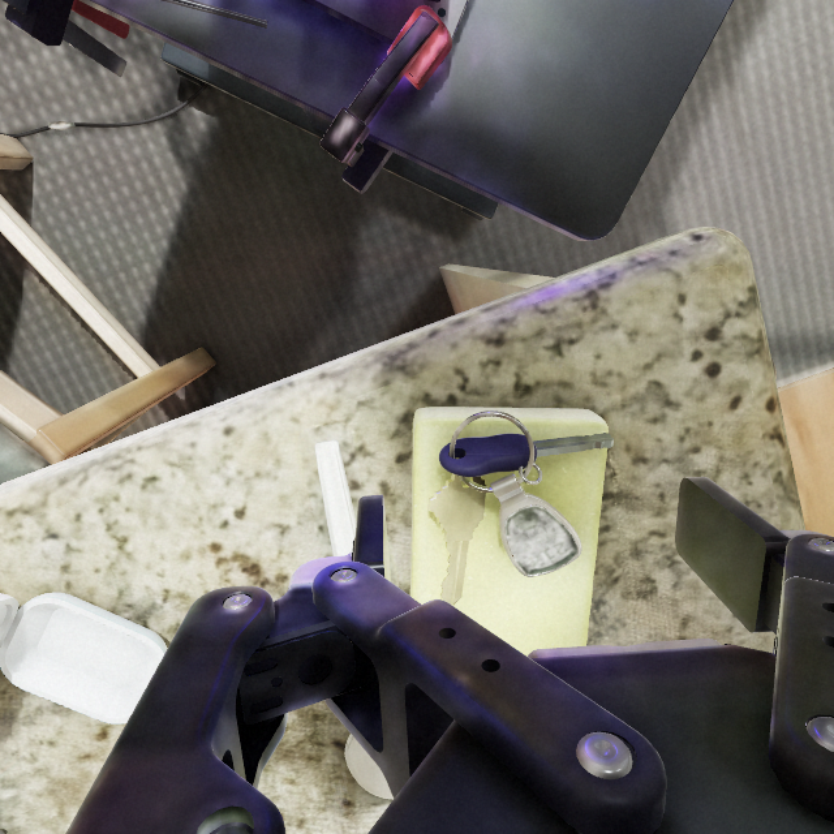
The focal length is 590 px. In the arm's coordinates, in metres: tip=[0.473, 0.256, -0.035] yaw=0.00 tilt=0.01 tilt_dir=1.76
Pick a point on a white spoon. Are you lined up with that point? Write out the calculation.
White spoon: at (339, 540)
Going straight down, the gripper lands at: (505, 470)
Gap right in the picture ≈ -0.060 m
Gap up in the picture ≈ -0.037 m
Picture right, in the arm's axes = (cos(yaw), sin(yaw)) = (cos(0.00), sin(0.00)) = (1.000, 0.000)
Picture up, in the arm's axes = (-sin(yaw), cos(yaw)) = (0.000, 1.000)
Move = gap right × picture right + gap up × picture up = -0.060 × (1.000, 0.000) + (-0.037) × (0.000, 1.000) = (-0.060, -0.037) m
New position = tip + move = (0.473, 0.256) + (-0.060, -0.037) = (0.413, 0.219) m
Distance to move = √((-0.060)² + (-0.037)²) = 0.070 m
Lined up (within 0.02 m)? 0.070 ≥ 0.02, so no
